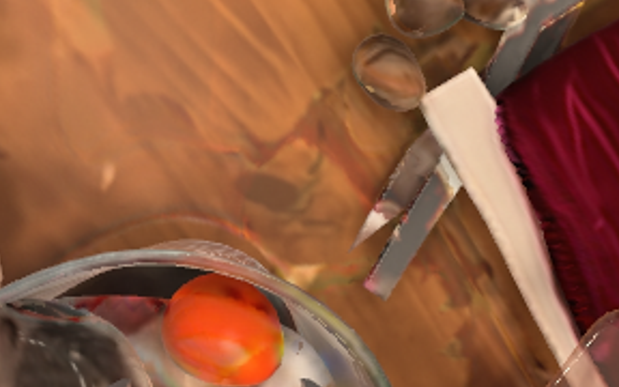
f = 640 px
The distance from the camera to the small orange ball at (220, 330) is 14.7 cm.
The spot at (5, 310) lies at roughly 12.7 cm from the camera.
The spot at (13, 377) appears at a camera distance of 13.4 cm.
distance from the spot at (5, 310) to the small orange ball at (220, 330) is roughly 4.7 cm
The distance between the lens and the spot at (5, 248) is 21.1 cm.
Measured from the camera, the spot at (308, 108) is 21.6 cm away.
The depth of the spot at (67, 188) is 21.0 cm.
